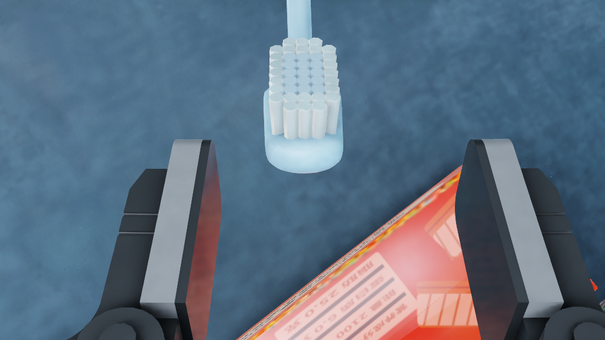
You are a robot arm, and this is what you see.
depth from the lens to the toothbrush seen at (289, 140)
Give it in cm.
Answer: 13.3 cm
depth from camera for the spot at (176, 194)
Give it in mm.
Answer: 116 mm
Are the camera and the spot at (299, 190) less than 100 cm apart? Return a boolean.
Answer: true
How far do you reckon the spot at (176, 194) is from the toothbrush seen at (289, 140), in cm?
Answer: 2.7 cm
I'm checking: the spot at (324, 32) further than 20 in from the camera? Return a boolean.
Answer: false
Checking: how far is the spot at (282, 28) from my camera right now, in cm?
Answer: 40.5 cm
